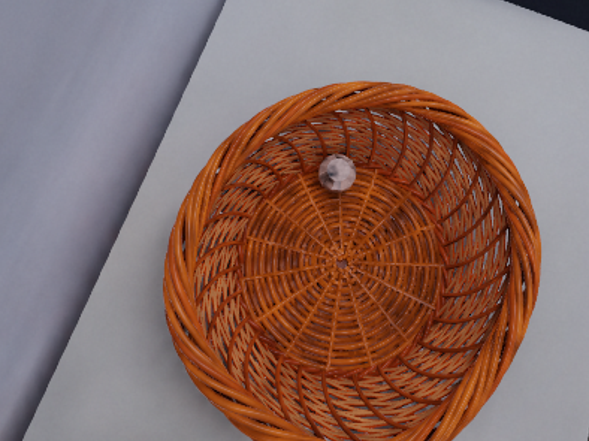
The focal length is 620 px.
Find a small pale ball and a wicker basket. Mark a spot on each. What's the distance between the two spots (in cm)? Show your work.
Small pale ball: pixel (338, 180), depth ~ 52.1 cm
Wicker basket: pixel (298, 262), depth ~ 51.7 cm
Gap in the image plane ~ 7.6 cm
Depth gap = 52.1 - 51.7 = 0.4 cm
Total distance = sqrt(gap in the image plane**2 + depth gap**2) = sqrt(7.6**2 + 0.4**2) = 7.6 cm
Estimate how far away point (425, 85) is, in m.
0.60
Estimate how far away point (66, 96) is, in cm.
39.2
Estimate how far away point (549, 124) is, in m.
0.59
